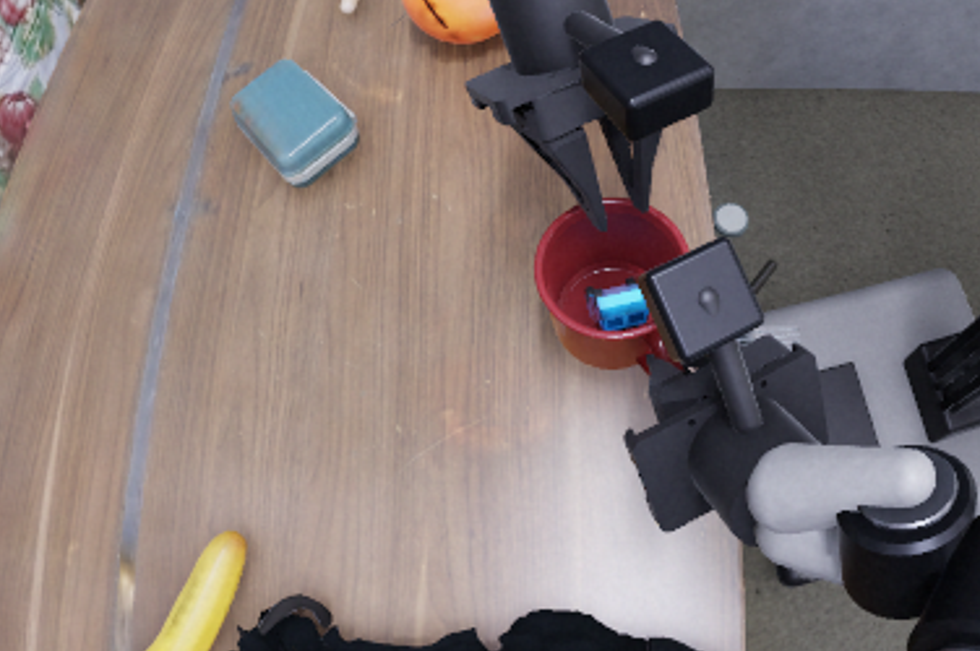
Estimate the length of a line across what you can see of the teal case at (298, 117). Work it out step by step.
Physical span ≈ 8.0 cm
Edge pixels: (263, 153), (328, 88)
Apparent span = sqrt((328 - 263)^2 + (153 - 88)^2) = 92 px
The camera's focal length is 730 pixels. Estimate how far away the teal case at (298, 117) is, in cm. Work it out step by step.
Depth = focal length * physical span / apparent span = 730 * 8.0 / 92 = 63.5 cm
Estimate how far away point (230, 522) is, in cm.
49.6
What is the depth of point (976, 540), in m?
0.204
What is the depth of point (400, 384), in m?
0.530
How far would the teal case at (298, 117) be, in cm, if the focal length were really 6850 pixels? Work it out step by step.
Depth = focal length * physical span / apparent span = 6850 * 8.0 / 92 = 595.7 cm
